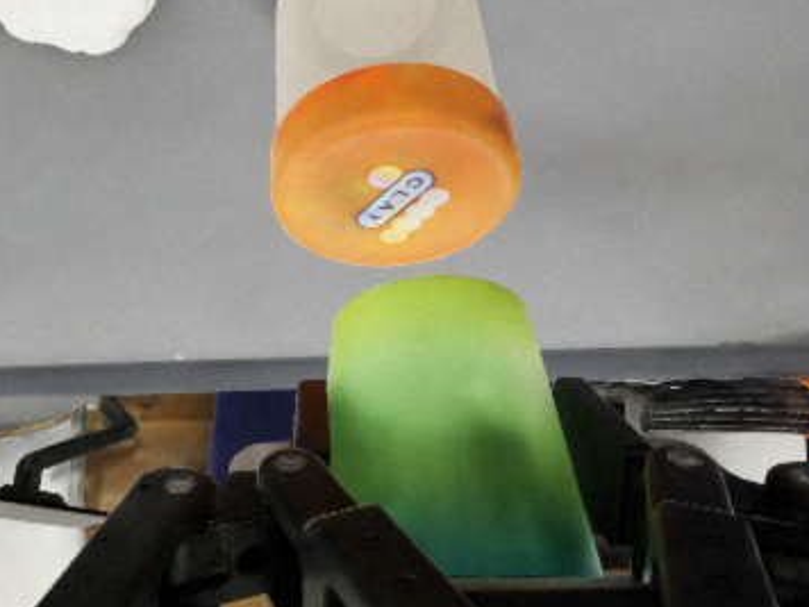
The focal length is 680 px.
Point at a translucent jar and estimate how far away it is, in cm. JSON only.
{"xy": [423, 12], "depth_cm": 18.8}
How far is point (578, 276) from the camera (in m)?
0.407
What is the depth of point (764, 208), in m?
0.354
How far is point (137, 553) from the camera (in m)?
0.095
